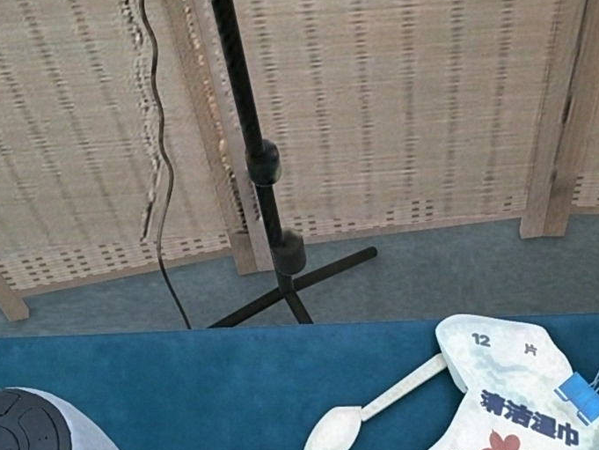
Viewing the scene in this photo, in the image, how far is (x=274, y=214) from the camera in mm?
1297

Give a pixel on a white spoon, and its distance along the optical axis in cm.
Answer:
(344, 427), 73.1 cm

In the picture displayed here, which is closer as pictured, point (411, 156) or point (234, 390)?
point (234, 390)

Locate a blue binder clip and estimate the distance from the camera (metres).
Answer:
[589, 408], 0.695 metres

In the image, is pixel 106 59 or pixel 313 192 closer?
pixel 106 59

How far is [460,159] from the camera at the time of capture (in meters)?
1.48

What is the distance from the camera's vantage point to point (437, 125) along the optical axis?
1405mm

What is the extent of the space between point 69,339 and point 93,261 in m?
0.80

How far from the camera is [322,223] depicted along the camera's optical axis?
5.212ft

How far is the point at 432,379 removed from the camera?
2.455 ft

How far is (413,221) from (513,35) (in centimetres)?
42.1

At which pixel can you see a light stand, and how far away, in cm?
(287, 240), 136.1 cm

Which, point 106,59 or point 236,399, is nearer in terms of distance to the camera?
point 236,399

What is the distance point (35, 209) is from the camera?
145.0cm

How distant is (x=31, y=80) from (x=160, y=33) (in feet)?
0.58

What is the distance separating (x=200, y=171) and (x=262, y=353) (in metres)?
0.70

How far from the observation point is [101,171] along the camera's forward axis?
4.607 ft

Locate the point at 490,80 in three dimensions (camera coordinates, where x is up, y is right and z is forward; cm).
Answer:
(19.2, 25.3, 133.5)

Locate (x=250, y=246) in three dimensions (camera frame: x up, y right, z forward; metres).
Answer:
(-0.034, -0.080, 1.620)

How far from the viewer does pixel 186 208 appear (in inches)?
59.51
